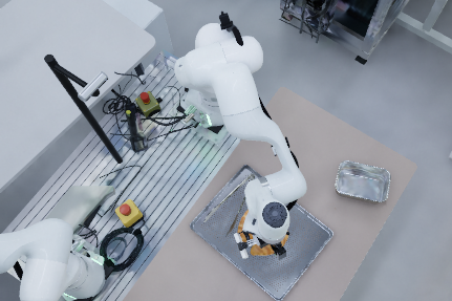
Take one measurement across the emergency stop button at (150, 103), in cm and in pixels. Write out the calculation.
True size: about 10.7 cm
Edge pixels: (143, 92), (157, 113)
Size in the image = sqrt((157 - 143)^2 + (113 - 92)^2) = 25 px
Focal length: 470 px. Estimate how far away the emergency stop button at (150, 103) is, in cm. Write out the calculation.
Distance from the camera = focal length * true size / size in the image = 470 * 10.7 / 25 = 201.2 cm
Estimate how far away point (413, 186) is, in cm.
264.3
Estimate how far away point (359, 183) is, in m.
1.727
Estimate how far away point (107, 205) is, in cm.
181.7
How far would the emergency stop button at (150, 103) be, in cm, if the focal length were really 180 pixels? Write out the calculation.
Distance from the camera = focal length * true size / size in the image = 180 * 10.7 / 25 = 77.0 cm
